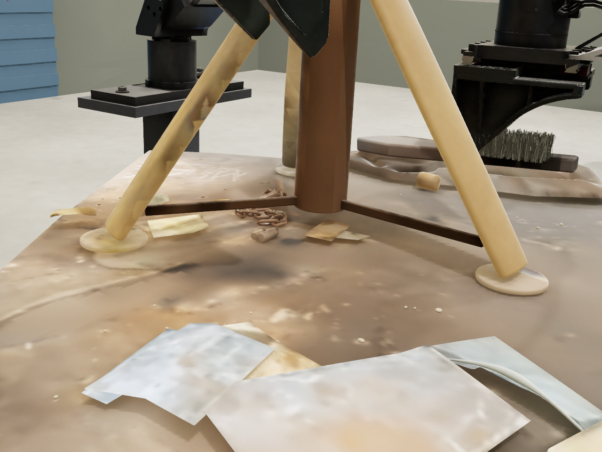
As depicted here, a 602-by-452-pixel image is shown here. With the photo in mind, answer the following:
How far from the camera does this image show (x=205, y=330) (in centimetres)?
32.1

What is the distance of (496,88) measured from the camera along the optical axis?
1.864ft

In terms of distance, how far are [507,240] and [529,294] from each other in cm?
3.3

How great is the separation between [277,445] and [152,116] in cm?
72.3

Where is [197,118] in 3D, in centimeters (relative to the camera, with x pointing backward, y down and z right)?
(-41.8, -6.4, -6.2)

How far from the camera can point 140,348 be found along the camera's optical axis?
1.023 ft

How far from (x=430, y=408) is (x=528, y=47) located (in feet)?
1.22

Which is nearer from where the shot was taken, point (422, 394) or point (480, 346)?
point (422, 394)

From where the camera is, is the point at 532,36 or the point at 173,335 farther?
the point at 532,36

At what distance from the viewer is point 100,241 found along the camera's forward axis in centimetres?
43.2

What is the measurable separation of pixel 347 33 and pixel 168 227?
0.17 metres

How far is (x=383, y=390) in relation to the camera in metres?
0.28

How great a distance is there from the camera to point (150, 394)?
0.27m

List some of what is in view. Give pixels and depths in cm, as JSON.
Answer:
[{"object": "wire brush", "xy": [505, 153], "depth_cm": 58.8}, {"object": "small tan cylinder", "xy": [432, 179], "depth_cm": 58.4}, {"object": "flat tan scrap", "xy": [331, 232], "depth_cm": 46.8}, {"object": "metal jack stand", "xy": [331, 98], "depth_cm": 44.6}]

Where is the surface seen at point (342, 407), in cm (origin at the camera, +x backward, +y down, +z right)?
(-26.6, 6.9, 1.6)

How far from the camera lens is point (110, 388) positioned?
0.27 metres

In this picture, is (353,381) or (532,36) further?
(532,36)

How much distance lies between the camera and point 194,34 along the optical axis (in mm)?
884
